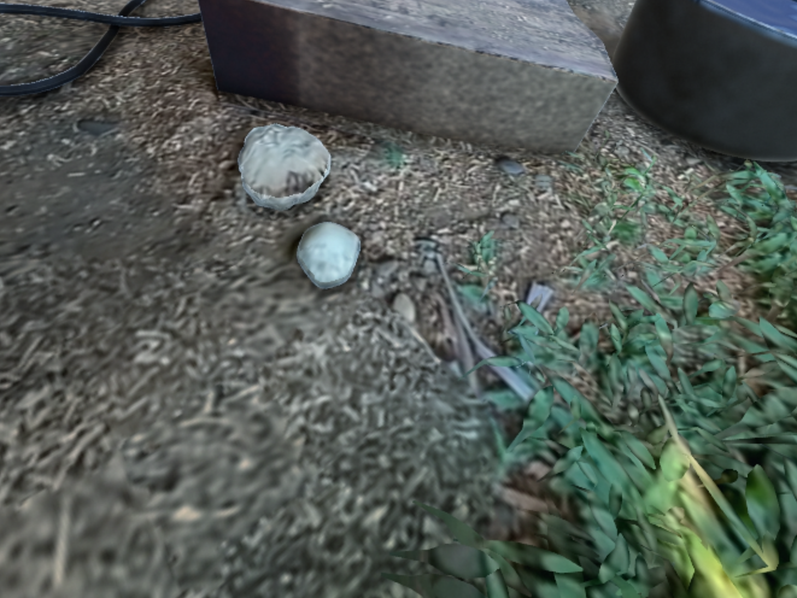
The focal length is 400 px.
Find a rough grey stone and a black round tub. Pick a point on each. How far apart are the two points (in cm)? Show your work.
Rough grey stone: pixel (299, 163), depth ≈ 22.6 cm
Black round tub: pixel (786, 57), depth ≈ 25.6 cm
Gap in the image plane ≈ 31.4 cm
Depth gap = 25.6 − 22.6 = 3.0 cm
Straight-line distance = √(gap in the image plane² + depth gap²) = √(31.4² + 3.0²) = 31.5 cm
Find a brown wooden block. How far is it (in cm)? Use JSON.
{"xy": [510, 94], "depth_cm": 26.7}
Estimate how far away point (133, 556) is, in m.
0.134
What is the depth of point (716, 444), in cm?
16.1
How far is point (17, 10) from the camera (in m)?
0.278
